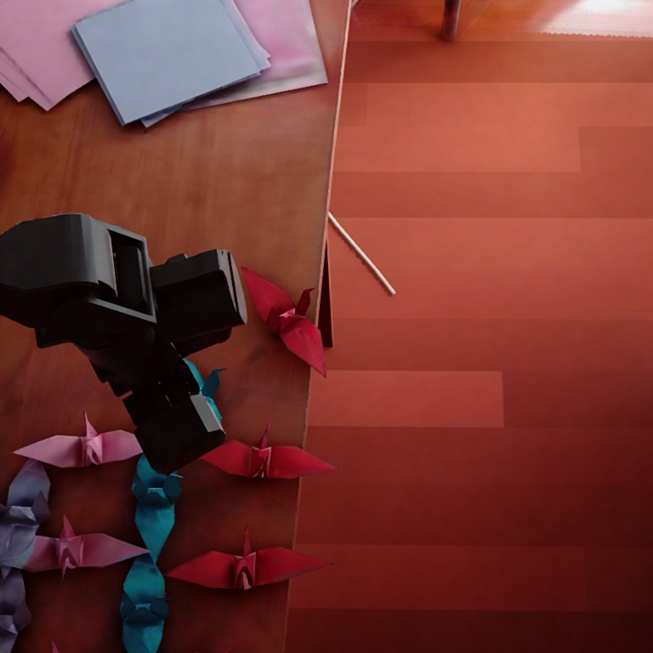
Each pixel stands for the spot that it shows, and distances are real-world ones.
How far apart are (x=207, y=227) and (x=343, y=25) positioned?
28.8cm

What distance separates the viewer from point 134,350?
1146 millimetres

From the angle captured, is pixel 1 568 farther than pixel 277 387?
No

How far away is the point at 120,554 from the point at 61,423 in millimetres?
153

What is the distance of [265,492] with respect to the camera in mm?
1333

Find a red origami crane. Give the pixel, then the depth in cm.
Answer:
(245, 564), 126.9 cm

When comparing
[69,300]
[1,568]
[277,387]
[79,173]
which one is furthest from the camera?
[79,173]

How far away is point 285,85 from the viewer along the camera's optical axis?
5.152 ft

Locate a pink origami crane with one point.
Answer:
(114,440)

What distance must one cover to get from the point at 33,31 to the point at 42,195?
209 millimetres

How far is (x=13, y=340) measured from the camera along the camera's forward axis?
56.06 inches

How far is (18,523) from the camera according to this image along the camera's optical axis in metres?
1.31

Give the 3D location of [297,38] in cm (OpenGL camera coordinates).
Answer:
(-3.0, 29.8, -160.4)

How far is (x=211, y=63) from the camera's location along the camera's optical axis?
1573 mm

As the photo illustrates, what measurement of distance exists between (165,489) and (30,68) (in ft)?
1.70

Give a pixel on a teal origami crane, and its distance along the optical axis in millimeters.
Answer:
(148, 487), 1329 millimeters

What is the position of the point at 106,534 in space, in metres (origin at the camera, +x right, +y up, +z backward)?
(-0.187, -0.177, -1.317)

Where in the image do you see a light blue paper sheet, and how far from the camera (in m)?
[190,64], 1.574 m

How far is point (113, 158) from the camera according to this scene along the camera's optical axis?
5.031 ft

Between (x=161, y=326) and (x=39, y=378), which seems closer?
(x=161, y=326)

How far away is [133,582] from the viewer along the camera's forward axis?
1.28 m
